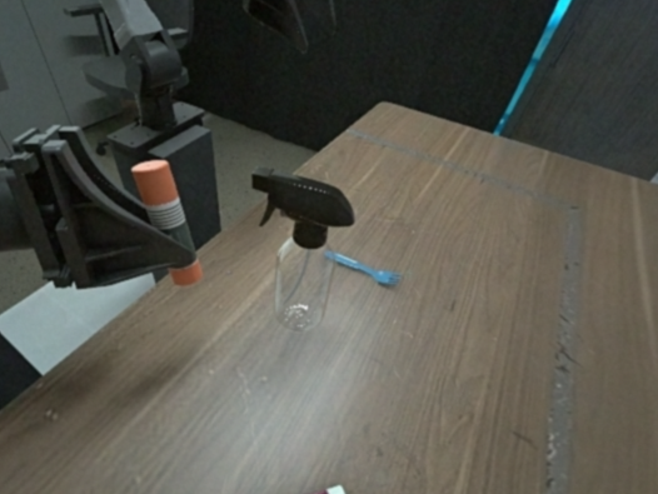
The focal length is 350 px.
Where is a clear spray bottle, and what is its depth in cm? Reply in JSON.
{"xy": [310, 285], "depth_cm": 33.5}
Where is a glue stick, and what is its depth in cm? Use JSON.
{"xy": [161, 219], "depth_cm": 27.4}
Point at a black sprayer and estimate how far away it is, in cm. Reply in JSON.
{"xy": [307, 198], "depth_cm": 28.6}
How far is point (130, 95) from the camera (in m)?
1.751
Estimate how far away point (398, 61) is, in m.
1.808
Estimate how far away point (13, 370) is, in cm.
54.4
